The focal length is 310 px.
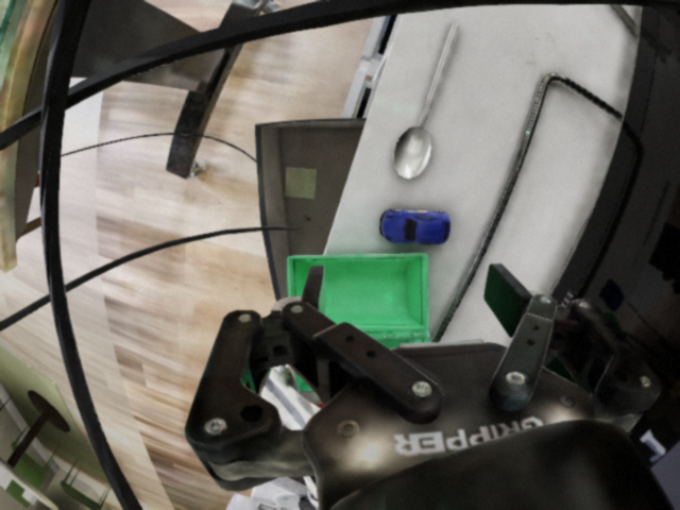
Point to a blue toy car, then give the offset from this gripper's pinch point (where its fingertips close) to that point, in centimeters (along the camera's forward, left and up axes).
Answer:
(415, 222), offset (12.0, -3.6, 3.9)

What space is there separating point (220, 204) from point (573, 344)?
975mm

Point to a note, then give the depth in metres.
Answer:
(299, 187), 0.498 metres

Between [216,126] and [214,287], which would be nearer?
[216,126]

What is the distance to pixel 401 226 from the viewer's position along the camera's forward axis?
295 millimetres

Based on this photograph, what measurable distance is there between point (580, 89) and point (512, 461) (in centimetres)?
36.0

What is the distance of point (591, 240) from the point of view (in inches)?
10.03

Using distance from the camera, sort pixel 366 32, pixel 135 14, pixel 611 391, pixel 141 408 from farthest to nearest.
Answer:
pixel 141 408 > pixel 366 32 > pixel 135 14 > pixel 611 391

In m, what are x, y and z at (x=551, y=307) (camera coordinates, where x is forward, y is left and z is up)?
(0.103, -0.083, -0.021)

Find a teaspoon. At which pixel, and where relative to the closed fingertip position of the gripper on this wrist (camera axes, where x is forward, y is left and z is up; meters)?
(406, 155), offset (0.114, -0.027, 0.103)

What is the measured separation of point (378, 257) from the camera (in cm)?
29.4

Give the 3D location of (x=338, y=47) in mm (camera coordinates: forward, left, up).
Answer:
(740, 4, 578)

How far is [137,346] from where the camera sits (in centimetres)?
119.8

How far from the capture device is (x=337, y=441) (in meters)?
0.063

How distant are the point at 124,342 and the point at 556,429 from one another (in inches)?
63.33

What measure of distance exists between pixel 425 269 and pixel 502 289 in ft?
0.513

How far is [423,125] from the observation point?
26.8 centimetres

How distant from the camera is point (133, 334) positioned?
116.7 cm

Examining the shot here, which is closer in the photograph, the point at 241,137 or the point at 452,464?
the point at 452,464

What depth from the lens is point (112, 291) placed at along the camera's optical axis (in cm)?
108.1
